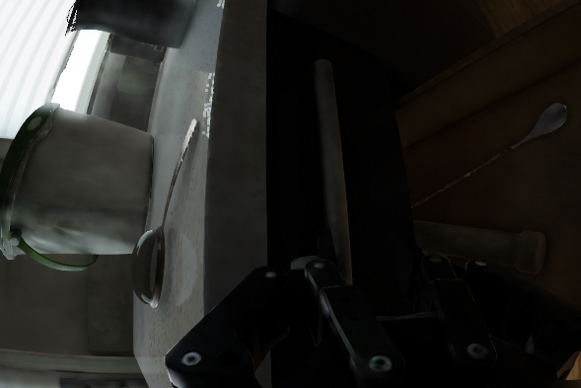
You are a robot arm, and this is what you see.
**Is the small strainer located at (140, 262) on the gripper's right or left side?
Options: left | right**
left

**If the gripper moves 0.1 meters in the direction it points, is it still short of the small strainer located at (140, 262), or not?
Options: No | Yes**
No

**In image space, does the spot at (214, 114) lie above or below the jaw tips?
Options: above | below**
above

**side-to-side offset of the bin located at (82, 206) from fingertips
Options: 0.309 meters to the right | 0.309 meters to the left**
0.309 meters to the left

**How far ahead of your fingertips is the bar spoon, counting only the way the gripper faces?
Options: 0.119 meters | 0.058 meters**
0.119 meters

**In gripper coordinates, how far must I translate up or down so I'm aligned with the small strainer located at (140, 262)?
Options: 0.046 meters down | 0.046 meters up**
0.046 meters down

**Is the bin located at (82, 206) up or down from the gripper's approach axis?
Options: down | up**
down

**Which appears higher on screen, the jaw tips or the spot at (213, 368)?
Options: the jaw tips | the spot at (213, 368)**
the jaw tips

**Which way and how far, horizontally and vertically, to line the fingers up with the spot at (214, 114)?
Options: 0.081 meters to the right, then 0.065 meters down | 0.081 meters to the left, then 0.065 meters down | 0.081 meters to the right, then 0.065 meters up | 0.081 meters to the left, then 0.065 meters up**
0.081 meters to the left, then 0.065 meters up

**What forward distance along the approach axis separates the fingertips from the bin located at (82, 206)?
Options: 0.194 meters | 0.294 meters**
0.194 meters

